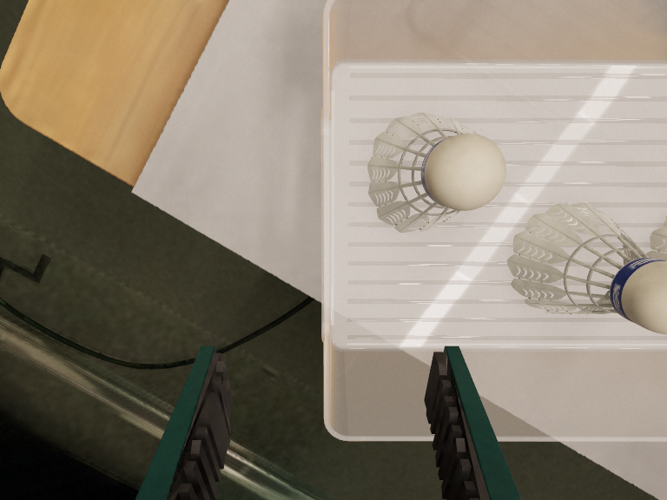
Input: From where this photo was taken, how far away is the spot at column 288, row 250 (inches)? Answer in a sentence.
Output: That's 8.6 inches.
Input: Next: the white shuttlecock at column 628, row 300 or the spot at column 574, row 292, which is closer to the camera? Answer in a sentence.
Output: That would be the white shuttlecock at column 628, row 300.
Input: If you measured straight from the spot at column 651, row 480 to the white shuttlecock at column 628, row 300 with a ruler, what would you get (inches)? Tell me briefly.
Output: Just about 6.8 inches.
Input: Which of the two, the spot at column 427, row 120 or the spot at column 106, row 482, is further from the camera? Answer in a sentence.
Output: The spot at column 106, row 482 is more distant.
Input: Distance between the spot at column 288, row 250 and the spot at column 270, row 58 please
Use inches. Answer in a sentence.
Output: The distance is about 3.8 inches.
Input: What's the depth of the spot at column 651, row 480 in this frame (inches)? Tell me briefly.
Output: About 9.7 inches.
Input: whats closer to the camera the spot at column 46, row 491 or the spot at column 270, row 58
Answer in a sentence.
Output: That's the spot at column 270, row 58.
